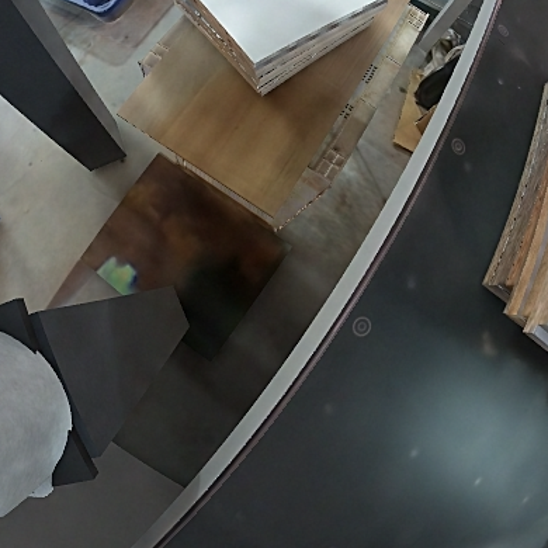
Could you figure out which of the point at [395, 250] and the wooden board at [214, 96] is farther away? Probably the wooden board at [214, 96].
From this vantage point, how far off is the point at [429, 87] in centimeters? Estimated at 115.0 cm.
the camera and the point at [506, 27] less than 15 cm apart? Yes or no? no
